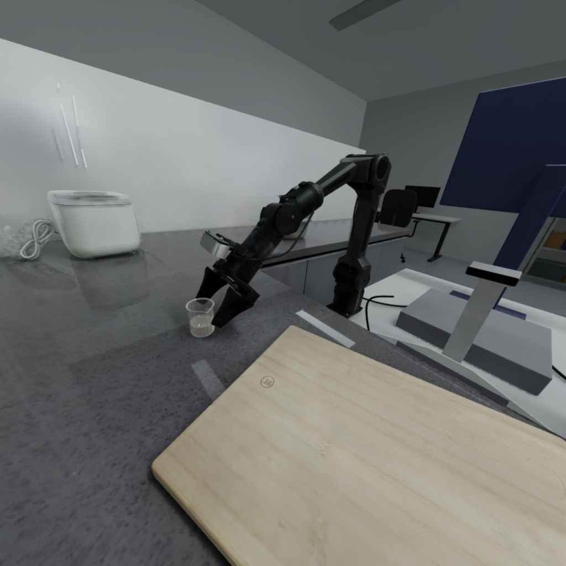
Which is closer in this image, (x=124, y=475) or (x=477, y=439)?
(x=124, y=475)

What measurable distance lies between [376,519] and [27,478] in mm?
321

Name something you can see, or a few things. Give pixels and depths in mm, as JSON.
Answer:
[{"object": "clear glass beaker", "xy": [199, 314], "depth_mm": 369}, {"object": "white kitchen appliance", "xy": [110, 230], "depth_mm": 685}]

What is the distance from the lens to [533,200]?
0.62 m

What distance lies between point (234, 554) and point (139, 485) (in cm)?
11.0

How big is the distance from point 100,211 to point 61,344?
47.5cm

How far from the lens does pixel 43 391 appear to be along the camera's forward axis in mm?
280

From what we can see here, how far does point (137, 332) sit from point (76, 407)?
0.14 metres

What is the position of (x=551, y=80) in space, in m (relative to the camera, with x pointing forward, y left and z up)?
(0.560, -0.704, 0.531)

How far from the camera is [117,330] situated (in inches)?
15.61

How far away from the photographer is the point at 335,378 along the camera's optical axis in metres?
0.31

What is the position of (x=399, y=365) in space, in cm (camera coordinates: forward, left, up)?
(36.8, -20.2, -14.2)

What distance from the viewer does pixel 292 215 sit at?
1.302 ft

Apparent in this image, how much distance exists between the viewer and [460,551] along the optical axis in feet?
0.55

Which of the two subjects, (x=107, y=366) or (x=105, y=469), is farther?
(x=107, y=366)

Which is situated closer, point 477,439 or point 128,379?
point 477,439

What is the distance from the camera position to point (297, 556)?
0.16m

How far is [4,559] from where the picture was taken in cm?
16.0
